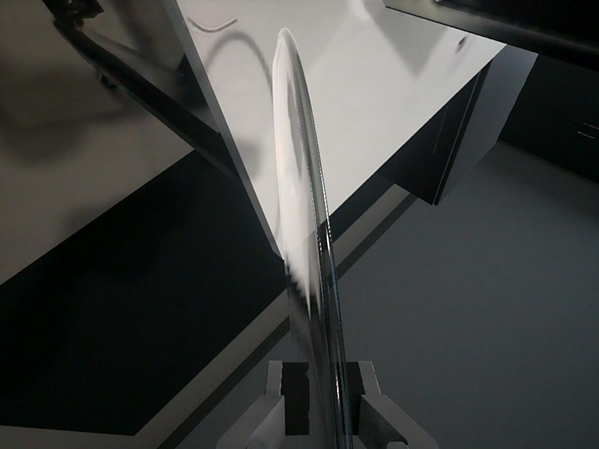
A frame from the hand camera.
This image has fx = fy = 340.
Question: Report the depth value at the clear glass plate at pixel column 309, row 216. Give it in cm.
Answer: 11.4 cm

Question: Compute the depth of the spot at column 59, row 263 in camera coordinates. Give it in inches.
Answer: 44.6 in

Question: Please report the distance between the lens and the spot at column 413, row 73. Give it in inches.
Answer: 21.3 in

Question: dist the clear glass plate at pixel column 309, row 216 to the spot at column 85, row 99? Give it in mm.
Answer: 1048 mm

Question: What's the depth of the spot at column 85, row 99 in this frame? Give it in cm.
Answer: 92.2 cm

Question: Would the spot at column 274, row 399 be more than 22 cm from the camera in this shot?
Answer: no

